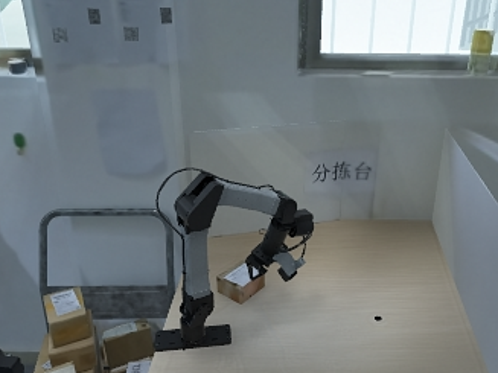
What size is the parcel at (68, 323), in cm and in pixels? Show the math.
Physical size ≈ 18.3 cm
Edge pixels: (61, 290), (72, 342)
Apparent size = √((72 - 61)² + (342 - 290)²) = 53 px
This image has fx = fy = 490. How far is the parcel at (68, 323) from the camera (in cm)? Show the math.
Distance = focal length × physical size / apparent size = 490 × 18.3 / 53 = 169.2 cm
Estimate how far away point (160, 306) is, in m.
1.818
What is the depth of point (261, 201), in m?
1.240
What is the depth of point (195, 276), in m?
1.218
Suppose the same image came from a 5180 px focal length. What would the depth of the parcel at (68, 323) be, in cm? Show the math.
Distance = focal length × physical size / apparent size = 5180 × 18.3 / 53 = 1788.6 cm
